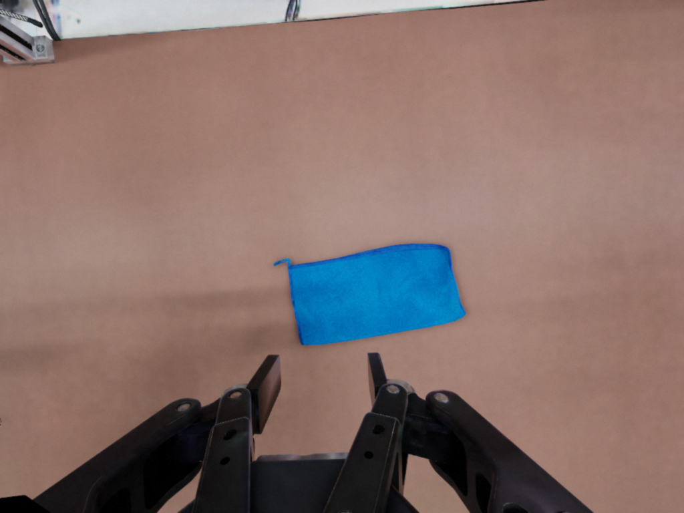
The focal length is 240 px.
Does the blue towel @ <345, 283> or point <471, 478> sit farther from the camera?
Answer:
That's the blue towel @ <345, 283>.
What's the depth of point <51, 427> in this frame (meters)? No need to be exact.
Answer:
Point <51, 427> sits about 0.46 m away.
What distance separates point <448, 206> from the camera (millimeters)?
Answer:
The depth is 435 mm.
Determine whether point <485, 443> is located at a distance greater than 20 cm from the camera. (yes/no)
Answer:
No
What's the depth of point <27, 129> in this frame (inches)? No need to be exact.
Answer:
Estimated at 17 in.
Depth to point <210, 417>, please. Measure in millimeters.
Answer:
The depth is 98 mm.
